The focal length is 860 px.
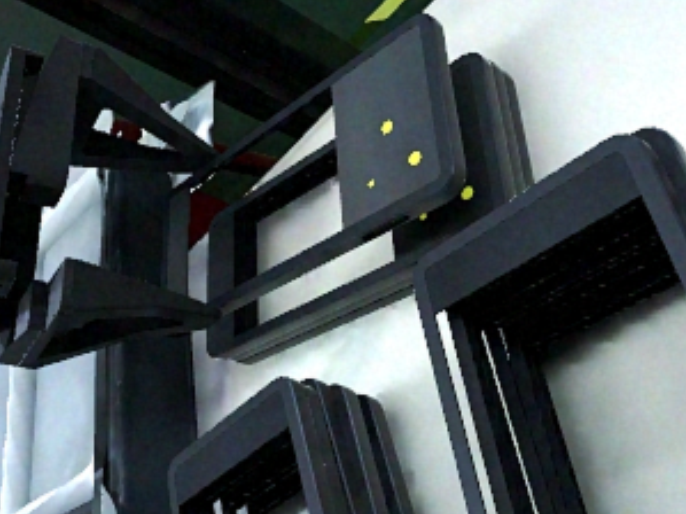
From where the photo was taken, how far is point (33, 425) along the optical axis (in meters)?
0.466

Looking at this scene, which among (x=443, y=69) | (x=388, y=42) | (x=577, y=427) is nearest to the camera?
(x=577, y=427)

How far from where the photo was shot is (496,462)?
0.766 feet

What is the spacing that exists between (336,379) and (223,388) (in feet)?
0.247

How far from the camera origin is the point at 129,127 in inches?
52.46

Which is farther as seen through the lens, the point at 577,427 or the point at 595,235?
the point at 577,427

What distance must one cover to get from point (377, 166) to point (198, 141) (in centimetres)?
10.5

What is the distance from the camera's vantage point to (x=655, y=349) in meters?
0.268

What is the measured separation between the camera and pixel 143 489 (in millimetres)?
373

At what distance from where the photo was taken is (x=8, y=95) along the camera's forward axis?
1.025ft

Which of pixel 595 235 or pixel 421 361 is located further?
pixel 421 361

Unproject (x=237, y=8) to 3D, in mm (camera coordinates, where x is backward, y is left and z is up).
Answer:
(-906, 113, 264)

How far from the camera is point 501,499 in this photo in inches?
9.02

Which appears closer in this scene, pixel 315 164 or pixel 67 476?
pixel 315 164

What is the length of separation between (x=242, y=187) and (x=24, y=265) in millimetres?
1447

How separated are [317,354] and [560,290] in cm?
13.4

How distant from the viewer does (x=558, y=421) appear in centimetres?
27.5

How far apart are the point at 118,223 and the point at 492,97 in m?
0.218

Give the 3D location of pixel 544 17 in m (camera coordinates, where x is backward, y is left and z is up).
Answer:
(-0.338, -0.074, 0.090)

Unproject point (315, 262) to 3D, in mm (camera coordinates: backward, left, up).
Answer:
(-318, 11, -2)

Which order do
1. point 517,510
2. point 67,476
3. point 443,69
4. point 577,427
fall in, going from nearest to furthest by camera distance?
point 517,510 < point 577,427 < point 443,69 < point 67,476

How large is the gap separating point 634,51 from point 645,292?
88mm

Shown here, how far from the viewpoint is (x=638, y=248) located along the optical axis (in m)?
0.249
